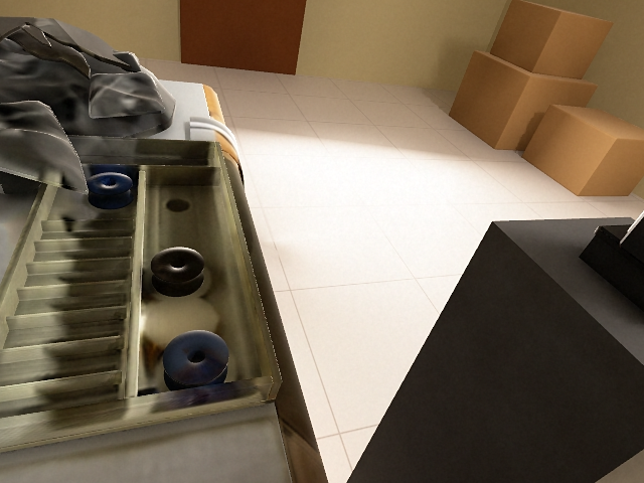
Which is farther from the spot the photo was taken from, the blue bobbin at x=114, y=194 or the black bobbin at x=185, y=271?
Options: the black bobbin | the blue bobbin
the blue bobbin
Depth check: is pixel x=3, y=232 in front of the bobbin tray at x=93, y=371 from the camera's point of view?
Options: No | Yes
No
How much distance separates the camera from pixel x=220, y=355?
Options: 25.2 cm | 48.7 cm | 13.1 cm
13.1 cm
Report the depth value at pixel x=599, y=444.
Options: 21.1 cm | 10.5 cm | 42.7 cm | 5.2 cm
21.1 cm
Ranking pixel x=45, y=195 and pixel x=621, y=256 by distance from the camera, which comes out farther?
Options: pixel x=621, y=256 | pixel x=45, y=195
pixel x=621, y=256
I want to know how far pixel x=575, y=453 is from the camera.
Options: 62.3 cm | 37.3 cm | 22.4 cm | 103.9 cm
22.4 cm
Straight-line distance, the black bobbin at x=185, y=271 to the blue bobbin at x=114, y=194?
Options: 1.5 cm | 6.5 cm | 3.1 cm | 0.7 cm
6.5 cm
